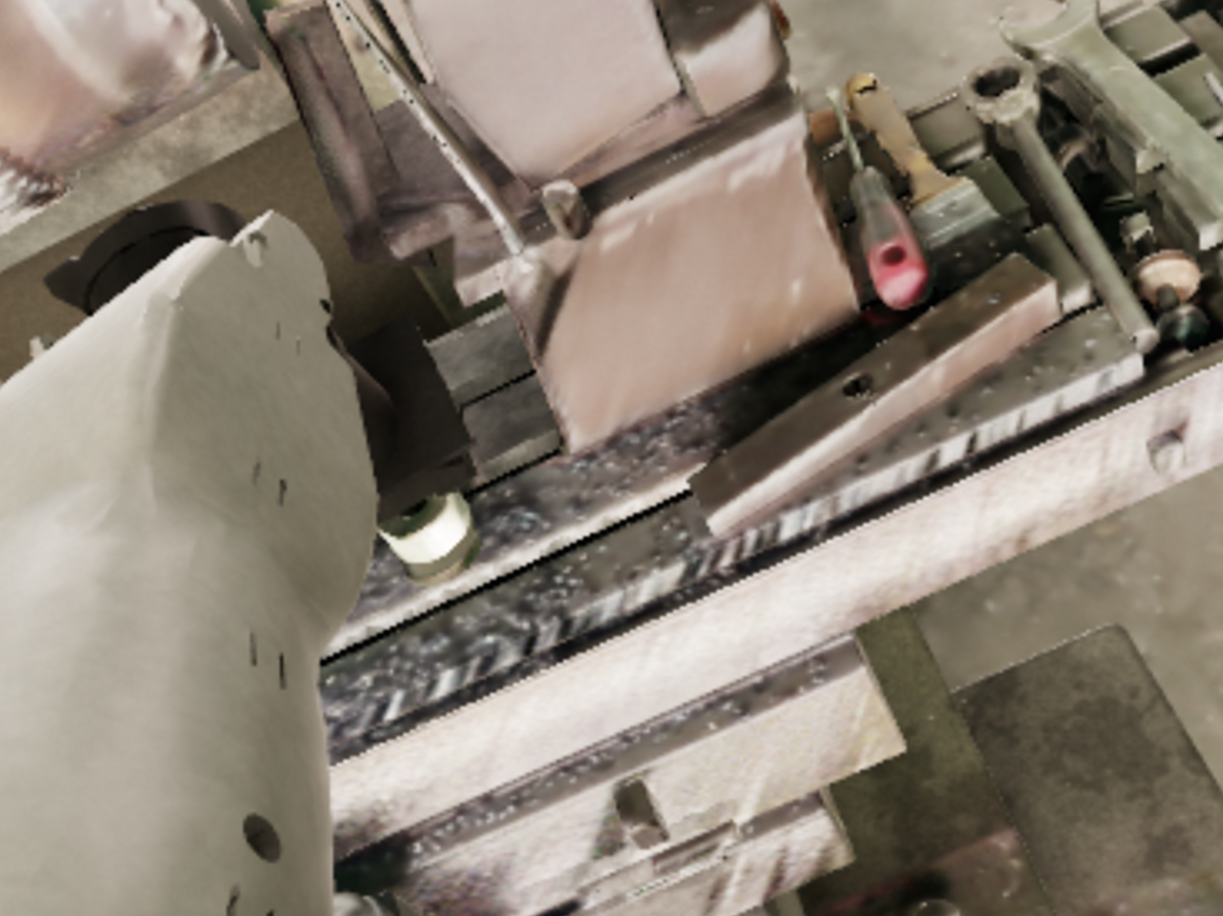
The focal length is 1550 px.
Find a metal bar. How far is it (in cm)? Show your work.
Position in the image: (851, 421)
Edges: (701, 509), (1051, 276)
Size in the image = sqrt((1051 - 701)^2 + (509 - 276)^2) = 420 px
Physical size: about 18.1 cm
Depth = focal length * physical size / size in the image = 1550 * 18.1 / 420 = 66.8 cm
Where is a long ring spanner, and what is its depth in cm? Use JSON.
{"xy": [1008, 111], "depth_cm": 76.9}
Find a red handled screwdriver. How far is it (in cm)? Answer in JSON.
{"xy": [901, 261], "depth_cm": 70.9}
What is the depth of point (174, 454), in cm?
37.2
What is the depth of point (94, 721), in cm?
29.0
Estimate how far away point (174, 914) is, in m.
0.27
